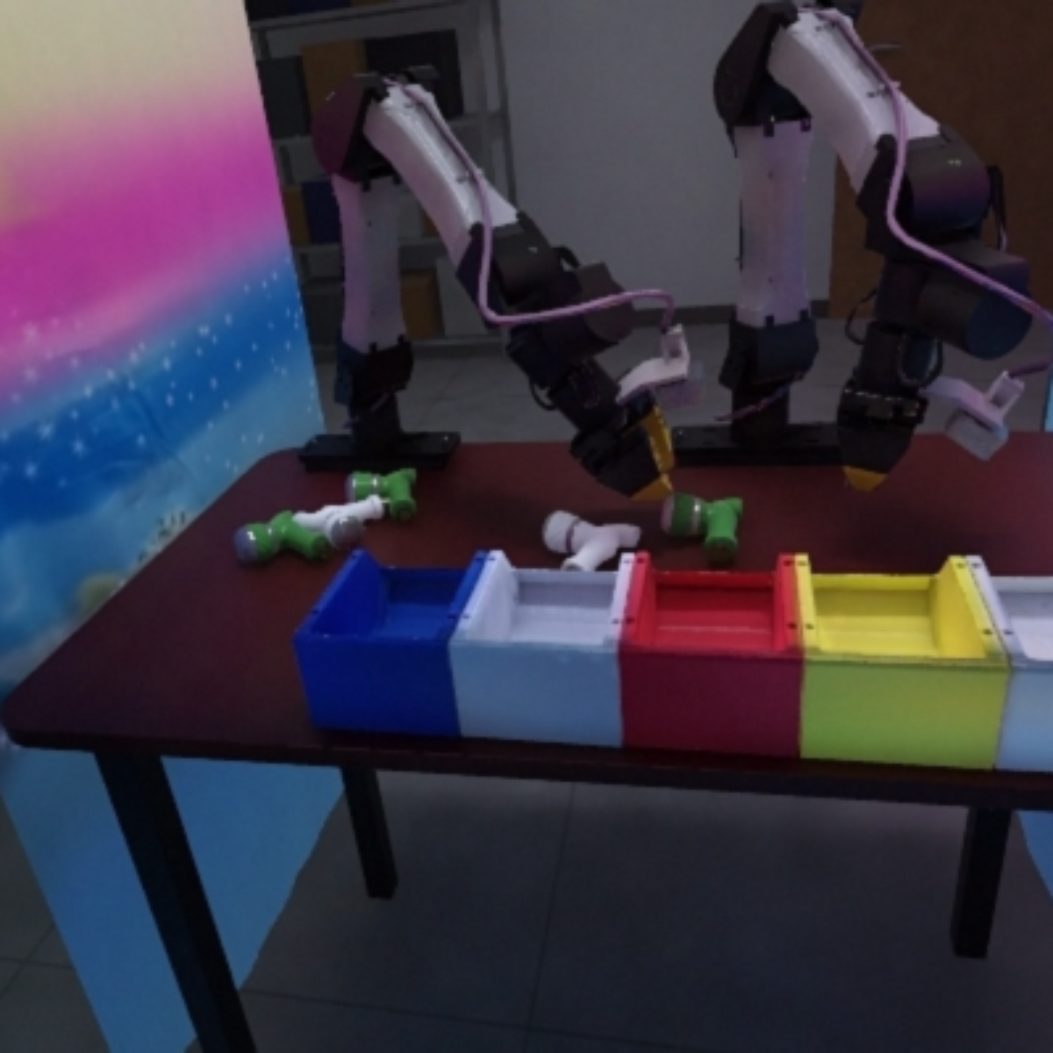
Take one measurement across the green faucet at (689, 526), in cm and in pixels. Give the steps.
True size ≈ 7.1 cm
Opposite edges: (661, 524), (734, 531)
Size in pixels = √((734 - 661)² + (531 - 524)²) = 73 px
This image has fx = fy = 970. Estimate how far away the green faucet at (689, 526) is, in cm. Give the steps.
Distance = focal length · true size / size in pixels = 970 · 7.1 / 73 = 94.3 cm
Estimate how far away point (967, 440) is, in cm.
79.5
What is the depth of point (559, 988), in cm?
136.3
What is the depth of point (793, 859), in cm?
152.0
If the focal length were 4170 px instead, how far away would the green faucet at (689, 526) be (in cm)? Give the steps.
Distance = focal length · true size / size in pixels = 4170 · 7.1 / 73 = 405.6 cm
